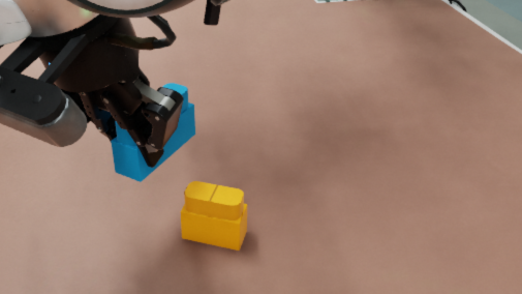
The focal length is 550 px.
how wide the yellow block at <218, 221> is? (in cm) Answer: 6.8 cm
